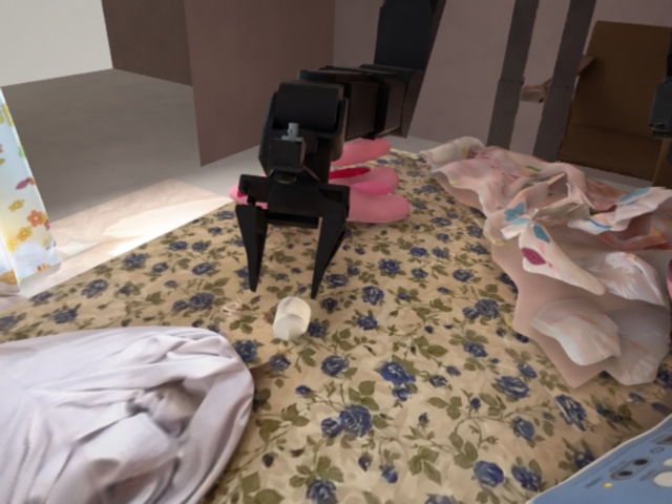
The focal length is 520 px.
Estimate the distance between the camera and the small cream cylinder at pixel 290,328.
1.5 ft
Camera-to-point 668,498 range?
0.9 ft
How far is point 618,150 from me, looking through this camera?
6.3 ft
